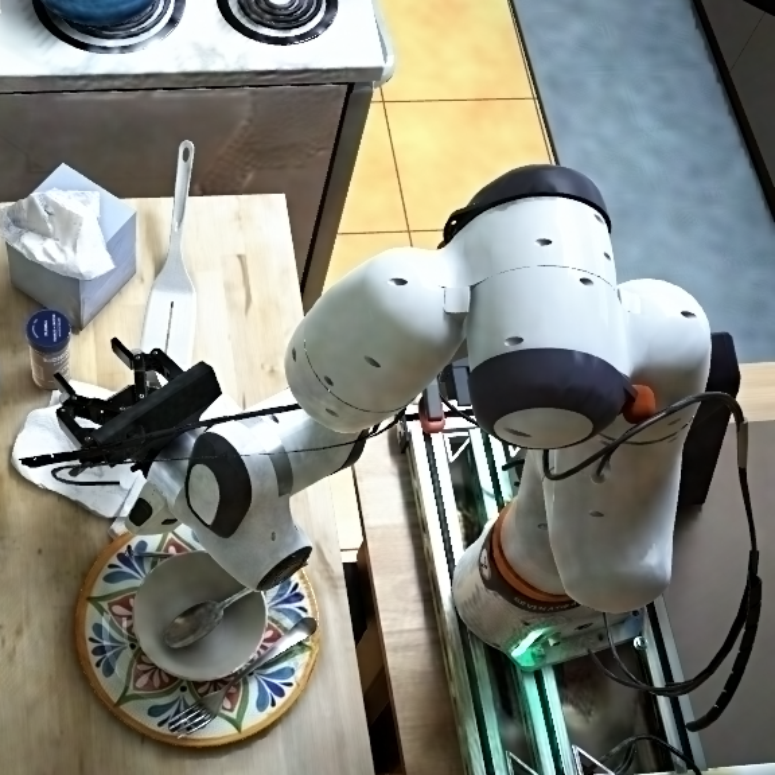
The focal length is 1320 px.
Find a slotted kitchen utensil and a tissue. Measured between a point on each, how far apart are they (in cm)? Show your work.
Slotted kitchen utensil: at (178, 289), depth ≈ 166.1 cm
Tissue: at (54, 238), depth ≈ 151.8 cm
Difference in the image plane ≈ 14.2 cm
Depth difference = 166.1 - 151.8 = 14.3 cm
Distance = √(difference in the image plane² + depth difference²) = √(14.2² + 14.3²) = 20.2 cm
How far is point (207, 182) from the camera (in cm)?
206.0
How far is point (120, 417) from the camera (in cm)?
130.1
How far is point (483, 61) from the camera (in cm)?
314.1
